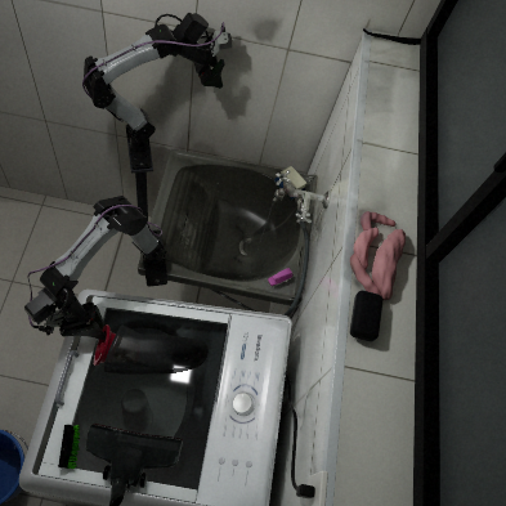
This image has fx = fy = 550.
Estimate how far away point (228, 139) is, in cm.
225.5
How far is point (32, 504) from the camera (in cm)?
226.2
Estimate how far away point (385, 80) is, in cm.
159.2
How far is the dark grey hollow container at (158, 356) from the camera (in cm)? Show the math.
Real span: about 25.2 cm
Edge pixels: (109, 347), (200, 365)
Apparent span = sqrt((200 - 109)^2 + (365 - 347)^2) = 93 px
Distance = focal length * real span / apparent span = 550 * 25.2 / 93 = 149.0 cm
